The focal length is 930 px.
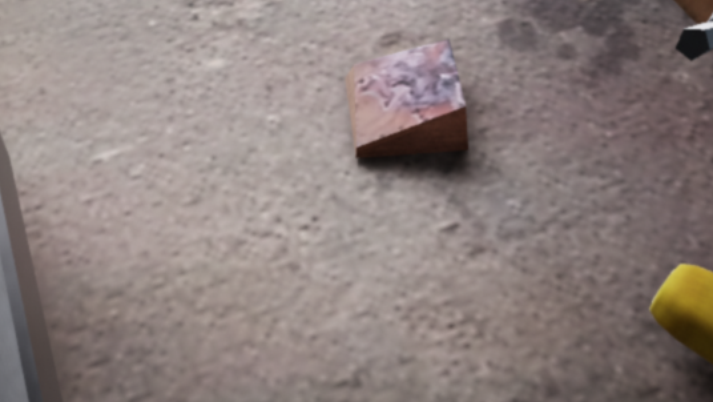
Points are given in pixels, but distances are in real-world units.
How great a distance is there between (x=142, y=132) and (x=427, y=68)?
16.5 centimetres

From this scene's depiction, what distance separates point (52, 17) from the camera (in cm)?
57.7

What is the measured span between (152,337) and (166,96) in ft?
0.508

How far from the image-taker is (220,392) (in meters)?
0.439

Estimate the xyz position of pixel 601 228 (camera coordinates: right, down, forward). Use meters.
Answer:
(0.129, 0.014, 0.490)

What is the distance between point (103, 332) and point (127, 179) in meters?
0.093

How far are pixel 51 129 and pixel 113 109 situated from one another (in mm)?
37

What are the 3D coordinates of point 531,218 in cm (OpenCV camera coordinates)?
(9.2, 1.0, 49.3)

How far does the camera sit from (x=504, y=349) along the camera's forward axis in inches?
17.79

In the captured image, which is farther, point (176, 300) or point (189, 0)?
point (189, 0)

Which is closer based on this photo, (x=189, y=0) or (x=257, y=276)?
(x=257, y=276)

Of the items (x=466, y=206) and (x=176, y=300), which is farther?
(x=466, y=206)

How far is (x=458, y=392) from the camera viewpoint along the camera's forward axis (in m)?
0.440

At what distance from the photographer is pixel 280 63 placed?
55.4cm

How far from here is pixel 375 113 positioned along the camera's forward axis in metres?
0.514

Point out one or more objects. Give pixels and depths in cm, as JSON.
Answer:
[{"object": "small reddish brown block", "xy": [393, 107], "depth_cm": 51.2}]

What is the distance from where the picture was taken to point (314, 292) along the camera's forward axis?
468mm

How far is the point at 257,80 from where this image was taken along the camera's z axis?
0.547 metres
